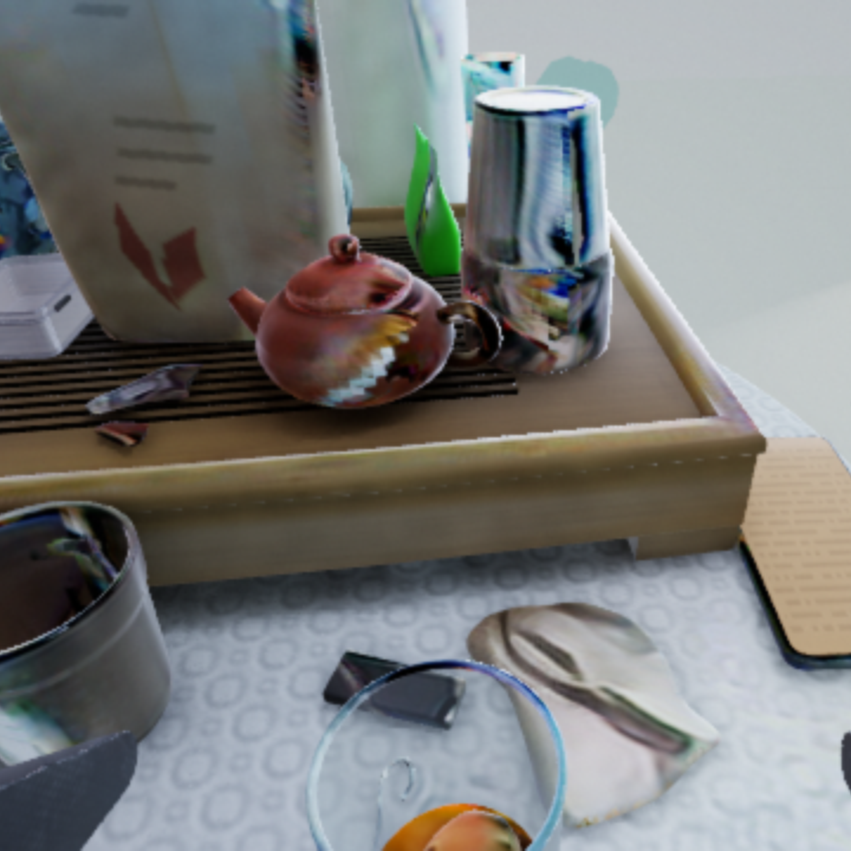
Prompt: Compute the displacement from the fingertips to the clear plastic box seen at 36,294 in the end-effector frame.
[A] 24.4 cm to the right, 10.5 cm down and 25.8 cm forward
[B] 24.4 cm to the left, 10.5 cm down and 25.8 cm forward
[C] 24.4 cm to the right, 10.5 cm up and 25.8 cm forward
[D] 24.4 cm to the left, 10.5 cm up and 25.8 cm forward
Response: D

Prompt: Need the left-right offset of the cup seen at 74,573 wrt the fingertips.
[A] 16.5 cm to the right
[B] 16.5 cm to the left
Response: B

Prompt: How far is the cup seen at 74,573 beyond where the jaws currently end, along the gripper axis?
[A] 15.9 cm
[B] 23.8 cm
Response: A

Prompt: Give the straight-line distance between the point at 197,554 and the tool tip.
[A] 11.3 cm
[B] 85.6 cm
[C] 22.3 cm
[D] 43.6 cm
Response: C

Prompt: right shift needed to reach the point at 29,559?
[A] Yes
[B] No
Response: B

